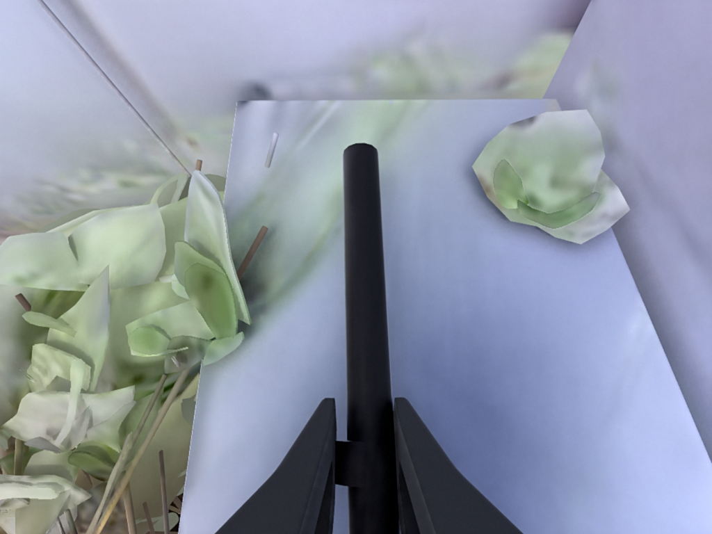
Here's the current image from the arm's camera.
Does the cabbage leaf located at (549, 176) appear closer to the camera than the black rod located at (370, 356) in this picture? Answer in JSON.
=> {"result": false}
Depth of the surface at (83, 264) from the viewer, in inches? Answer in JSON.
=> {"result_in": 8}
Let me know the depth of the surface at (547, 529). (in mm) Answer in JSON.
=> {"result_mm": 128}
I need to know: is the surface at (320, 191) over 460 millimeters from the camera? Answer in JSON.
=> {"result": false}
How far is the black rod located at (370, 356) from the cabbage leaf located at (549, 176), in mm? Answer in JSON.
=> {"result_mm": 122}
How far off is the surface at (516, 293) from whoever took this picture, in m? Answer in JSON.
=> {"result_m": 0.17}
